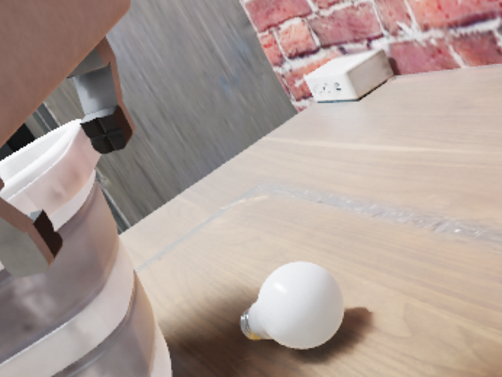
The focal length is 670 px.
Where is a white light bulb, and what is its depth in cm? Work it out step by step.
Pixel: (289, 295)
Edges: (258, 296), (343, 314)
Size in pixels = sqrt((343 - 258)^2 + (314 - 296)^2) = 87 px
Physical size ≈ 5.9 cm
Distance from the camera = focal length * physical size / size in pixels = 670 * 5.9 / 87 = 45.4 cm
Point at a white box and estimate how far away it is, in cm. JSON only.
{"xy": [360, 70], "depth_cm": 95.1}
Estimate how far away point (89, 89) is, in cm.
31.1
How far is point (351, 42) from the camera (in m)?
1.031
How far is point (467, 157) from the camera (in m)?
0.600
